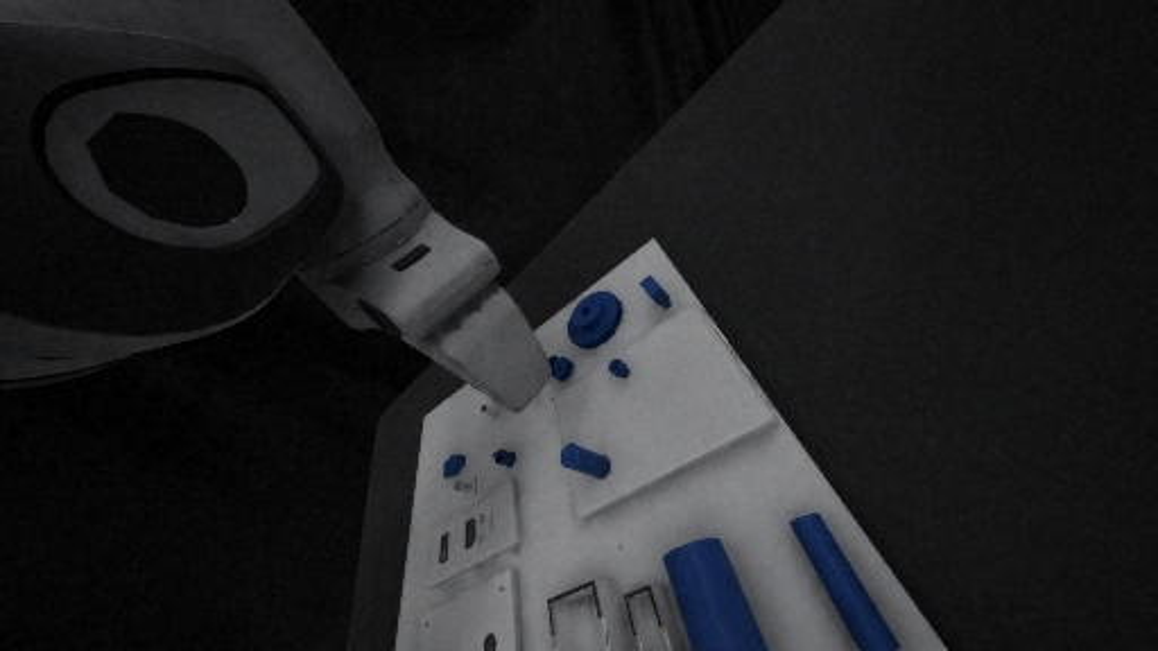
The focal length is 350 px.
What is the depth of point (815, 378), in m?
0.212
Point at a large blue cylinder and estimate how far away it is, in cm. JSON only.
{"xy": [695, 586], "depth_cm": 16.6}
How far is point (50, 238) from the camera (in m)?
0.086
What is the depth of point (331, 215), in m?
0.156
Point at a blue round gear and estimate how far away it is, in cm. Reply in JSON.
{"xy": [598, 315], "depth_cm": 32.8}
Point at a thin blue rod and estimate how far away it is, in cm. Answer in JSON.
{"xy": [842, 573], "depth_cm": 15.2}
